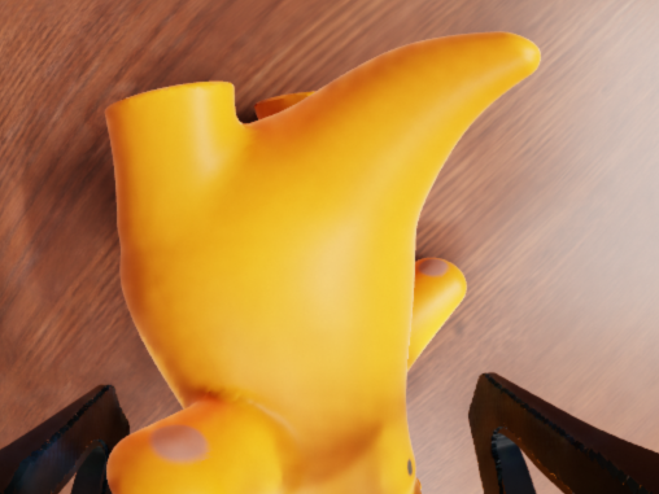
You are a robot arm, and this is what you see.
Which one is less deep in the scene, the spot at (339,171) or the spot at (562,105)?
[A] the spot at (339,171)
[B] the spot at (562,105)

A

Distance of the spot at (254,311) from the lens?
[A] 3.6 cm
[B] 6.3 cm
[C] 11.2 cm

B

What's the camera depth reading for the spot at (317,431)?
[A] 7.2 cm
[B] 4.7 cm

A

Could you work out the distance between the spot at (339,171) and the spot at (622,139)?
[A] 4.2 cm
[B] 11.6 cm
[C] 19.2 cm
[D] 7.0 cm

B

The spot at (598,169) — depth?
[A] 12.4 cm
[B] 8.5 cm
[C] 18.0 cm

A

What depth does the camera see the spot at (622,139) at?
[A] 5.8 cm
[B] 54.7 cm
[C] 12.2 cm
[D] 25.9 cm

C

